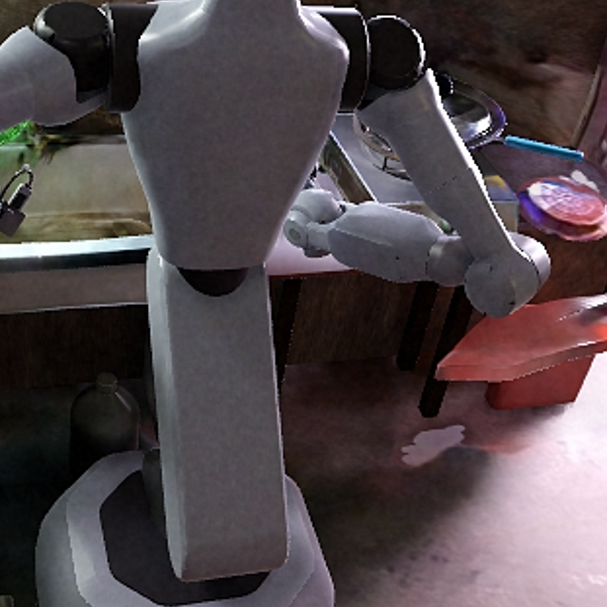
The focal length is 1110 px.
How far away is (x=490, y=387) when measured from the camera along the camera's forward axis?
278.8 cm

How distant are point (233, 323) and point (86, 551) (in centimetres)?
55.4

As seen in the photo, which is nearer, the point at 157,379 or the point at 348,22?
the point at 348,22

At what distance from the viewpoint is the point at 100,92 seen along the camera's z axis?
142.2 centimetres

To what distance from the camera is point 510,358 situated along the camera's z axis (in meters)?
2.425

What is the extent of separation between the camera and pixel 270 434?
1.671m

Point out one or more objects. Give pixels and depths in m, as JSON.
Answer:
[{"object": "pink disc", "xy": [545, 209], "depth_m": 2.270}, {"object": "red stool", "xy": [570, 340], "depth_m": 2.480}]

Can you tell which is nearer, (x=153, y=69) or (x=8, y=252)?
(x=153, y=69)

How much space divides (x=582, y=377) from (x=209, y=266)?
4.854 ft

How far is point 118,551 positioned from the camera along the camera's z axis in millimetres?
1930

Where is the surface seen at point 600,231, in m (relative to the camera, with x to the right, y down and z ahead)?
(0.605, -0.146, 2.267)

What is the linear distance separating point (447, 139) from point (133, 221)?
2.917 ft

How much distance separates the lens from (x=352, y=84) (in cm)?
148.4

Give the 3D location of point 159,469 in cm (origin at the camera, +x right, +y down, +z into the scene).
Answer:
(-24.9, 28.7, 190.0)

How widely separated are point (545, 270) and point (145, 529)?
0.874m

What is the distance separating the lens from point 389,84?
4.929ft

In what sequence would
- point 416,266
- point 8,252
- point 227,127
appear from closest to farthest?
point 227,127 < point 416,266 < point 8,252

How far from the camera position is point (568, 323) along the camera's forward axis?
254.2cm
